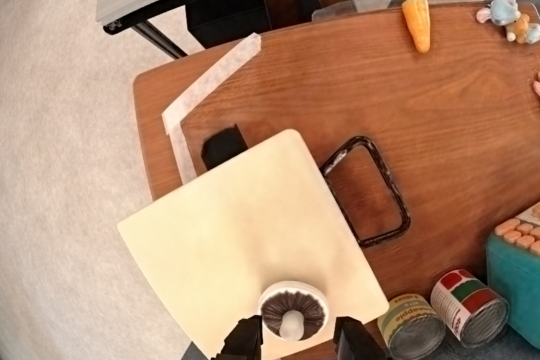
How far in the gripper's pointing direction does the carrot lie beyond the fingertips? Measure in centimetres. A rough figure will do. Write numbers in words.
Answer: Twelve centimetres
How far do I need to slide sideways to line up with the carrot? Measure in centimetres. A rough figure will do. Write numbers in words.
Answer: Right by thirteen centimetres
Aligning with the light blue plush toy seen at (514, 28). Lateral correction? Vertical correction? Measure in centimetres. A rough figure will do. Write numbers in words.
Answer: Right by twenty-eight centimetres / up by twenty-six centimetres
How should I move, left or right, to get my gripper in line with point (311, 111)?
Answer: Right
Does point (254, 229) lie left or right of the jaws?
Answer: Left
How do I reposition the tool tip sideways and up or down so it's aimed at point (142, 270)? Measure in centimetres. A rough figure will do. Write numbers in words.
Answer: Left by twelve centimetres / up by one centimetre
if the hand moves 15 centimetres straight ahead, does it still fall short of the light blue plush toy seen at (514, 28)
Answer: No
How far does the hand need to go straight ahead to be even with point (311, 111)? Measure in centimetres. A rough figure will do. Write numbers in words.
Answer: Fourteen centimetres
